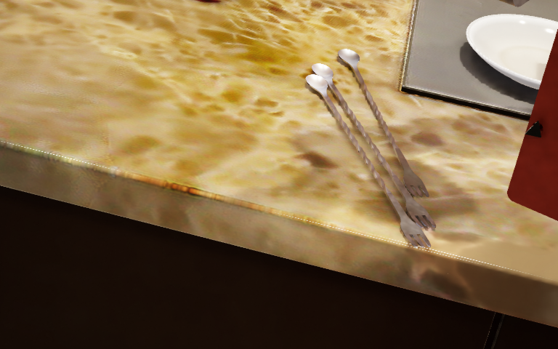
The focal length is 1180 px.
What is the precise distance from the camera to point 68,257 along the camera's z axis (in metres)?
0.972

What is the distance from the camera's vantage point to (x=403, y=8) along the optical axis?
1.241 metres

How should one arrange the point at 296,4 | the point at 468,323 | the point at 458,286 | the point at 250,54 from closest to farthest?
the point at 458,286 < the point at 468,323 < the point at 250,54 < the point at 296,4

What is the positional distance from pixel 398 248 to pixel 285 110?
0.198 metres

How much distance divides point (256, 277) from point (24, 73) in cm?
25.7

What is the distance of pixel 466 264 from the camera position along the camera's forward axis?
2.791 feet

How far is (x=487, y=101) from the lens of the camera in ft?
3.495

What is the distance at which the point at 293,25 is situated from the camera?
45.44 inches

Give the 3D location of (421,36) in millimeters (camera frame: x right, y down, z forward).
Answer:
(141, -136, 1168)

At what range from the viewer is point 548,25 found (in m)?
1.197

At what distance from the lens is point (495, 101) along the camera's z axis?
106.8cm

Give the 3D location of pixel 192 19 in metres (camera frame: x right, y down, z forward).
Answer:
(-0.083, -0.148, 1.128)

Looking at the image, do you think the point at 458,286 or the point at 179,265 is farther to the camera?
the point at 179,265

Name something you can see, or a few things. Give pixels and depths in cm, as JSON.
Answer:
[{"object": "silver utensil", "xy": [323, 73], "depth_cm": 106.9}]

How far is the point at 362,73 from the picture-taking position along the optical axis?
1.088m

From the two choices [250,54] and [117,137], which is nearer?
[117,137]

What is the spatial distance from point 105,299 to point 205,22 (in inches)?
11.68

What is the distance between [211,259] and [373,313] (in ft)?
0.445
